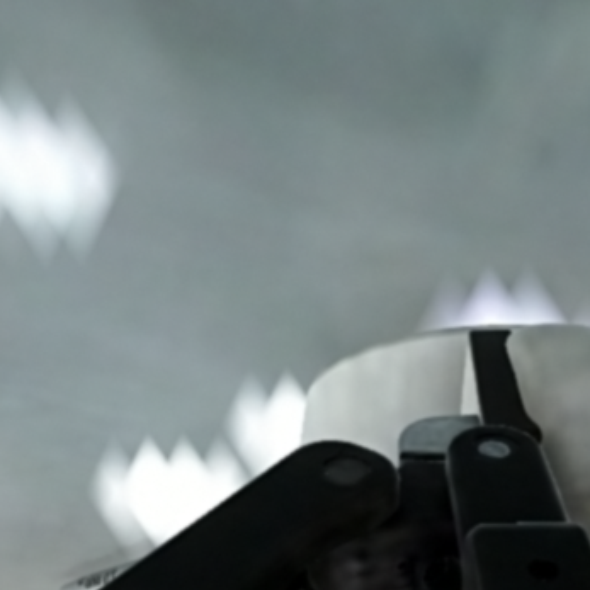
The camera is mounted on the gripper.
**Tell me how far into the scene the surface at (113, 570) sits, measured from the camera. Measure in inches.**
approximately 17 inches

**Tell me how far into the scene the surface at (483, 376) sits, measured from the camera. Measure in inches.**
approximately 6 inches

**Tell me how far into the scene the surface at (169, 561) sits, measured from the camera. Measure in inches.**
approximately 4 inches

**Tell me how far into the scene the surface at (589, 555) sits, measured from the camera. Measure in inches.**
approximately 4 inches

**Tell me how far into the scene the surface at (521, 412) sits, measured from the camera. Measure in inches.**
approximately 5 inches

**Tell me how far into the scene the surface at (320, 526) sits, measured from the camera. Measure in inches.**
approximately 4 inches

